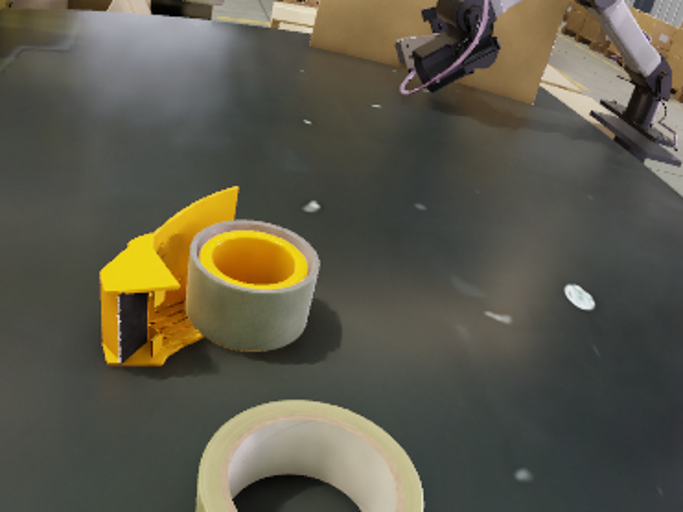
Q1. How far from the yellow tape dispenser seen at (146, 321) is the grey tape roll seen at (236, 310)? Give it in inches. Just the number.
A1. 2.2

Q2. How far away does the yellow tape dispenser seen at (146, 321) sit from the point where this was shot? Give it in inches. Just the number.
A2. 14.1

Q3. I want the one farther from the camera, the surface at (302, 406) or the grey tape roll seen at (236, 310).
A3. grey tape roll seen at (236, 310)

